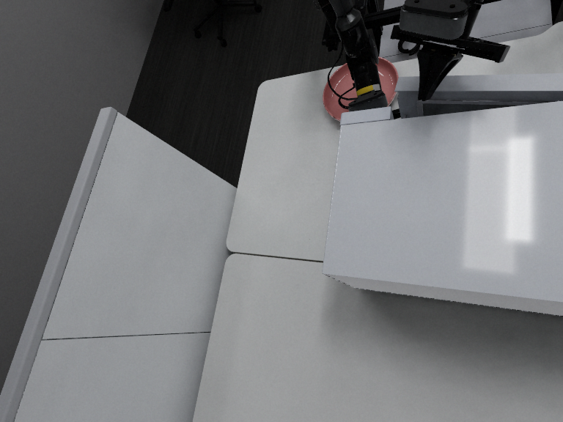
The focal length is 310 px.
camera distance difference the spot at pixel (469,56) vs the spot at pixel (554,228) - 38.4 cm.
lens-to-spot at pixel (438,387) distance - 60.7 cm.
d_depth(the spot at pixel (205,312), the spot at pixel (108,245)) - 25.9 cm.
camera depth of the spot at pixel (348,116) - 58.4 cm.
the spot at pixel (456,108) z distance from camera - 55.0 cm.
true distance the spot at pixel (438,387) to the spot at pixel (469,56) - 76.8 cm.
